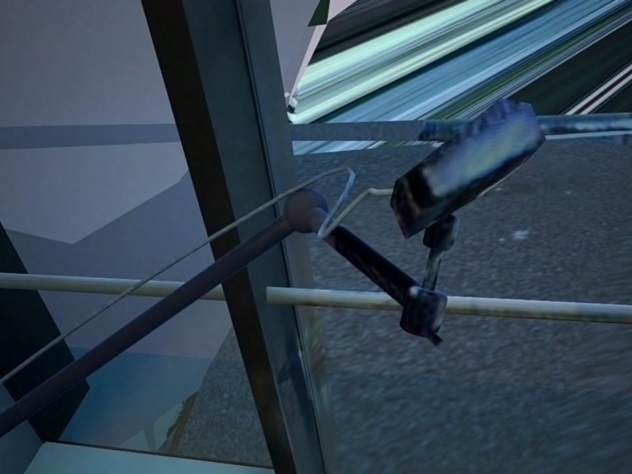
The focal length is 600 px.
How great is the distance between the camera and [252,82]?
1.07m

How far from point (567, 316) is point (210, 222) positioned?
0.66 m

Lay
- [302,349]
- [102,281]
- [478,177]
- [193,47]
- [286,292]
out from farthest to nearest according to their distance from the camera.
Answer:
1. [302,349]
2. [102,281]
3. [286,292]
4. [193,47]
5. [478,177]

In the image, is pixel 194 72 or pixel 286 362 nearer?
pixel 194 72

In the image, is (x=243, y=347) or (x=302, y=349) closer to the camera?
(x=243, y=347)

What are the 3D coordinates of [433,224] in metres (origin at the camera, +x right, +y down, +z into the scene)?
(0.096, -0.010, 0.488)

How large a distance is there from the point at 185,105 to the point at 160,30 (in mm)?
114

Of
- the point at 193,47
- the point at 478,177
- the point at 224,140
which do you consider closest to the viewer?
the point at 478,177

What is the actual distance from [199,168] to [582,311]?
28.11 inches

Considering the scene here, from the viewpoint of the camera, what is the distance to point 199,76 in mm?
875

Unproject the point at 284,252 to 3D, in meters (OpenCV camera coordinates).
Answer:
(-0.068, 0.034, 1.306)

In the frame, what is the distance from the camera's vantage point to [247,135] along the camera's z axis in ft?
3.51

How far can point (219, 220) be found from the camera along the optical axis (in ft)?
3.41

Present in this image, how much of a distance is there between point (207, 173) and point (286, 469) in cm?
87.0

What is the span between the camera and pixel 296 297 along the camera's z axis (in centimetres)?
118.7

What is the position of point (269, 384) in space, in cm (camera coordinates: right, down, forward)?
(-10.0, 31.7, 129.9)

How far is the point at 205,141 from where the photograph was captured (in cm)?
94.2

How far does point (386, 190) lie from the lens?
0.49 m

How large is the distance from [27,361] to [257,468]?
4.366 feet

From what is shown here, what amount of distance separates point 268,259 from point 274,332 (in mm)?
166

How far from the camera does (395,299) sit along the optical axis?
51.9cm

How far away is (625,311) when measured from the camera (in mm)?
1046

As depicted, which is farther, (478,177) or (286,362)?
(286,362)
